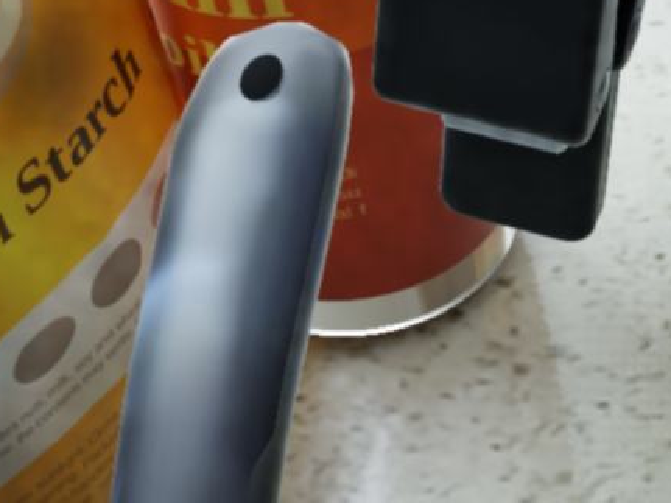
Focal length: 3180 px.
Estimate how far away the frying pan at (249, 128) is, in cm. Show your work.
Real size ≈ 2.7 cm
Edge pixels: (152, 252), (320, 284)
Apparent size = sqrt((320 - 152)^2 + (284 - 252)^2) = 171 px
Distance = focal length * real size / apparent size = 3180 * 2.7 / 171 = 50.2 cm
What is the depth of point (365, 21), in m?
0.629
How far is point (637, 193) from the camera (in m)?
0.714
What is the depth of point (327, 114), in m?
0.513
